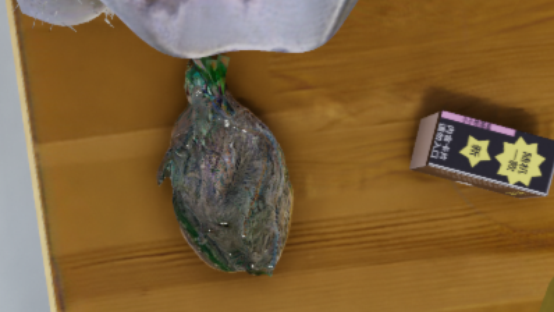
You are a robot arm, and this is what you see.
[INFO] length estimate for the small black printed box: 0.053 m
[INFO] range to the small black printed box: 0.304 m
